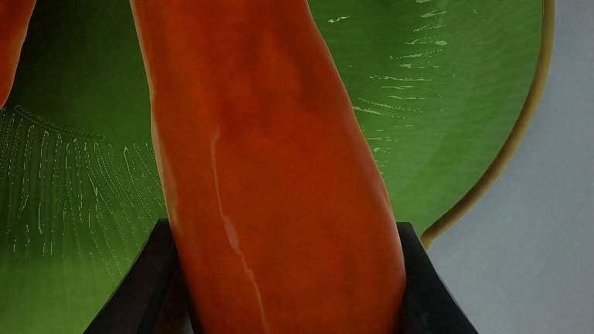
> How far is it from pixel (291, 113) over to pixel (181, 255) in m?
0.030
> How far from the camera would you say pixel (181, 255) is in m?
0.109
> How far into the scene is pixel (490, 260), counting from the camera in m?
0.212
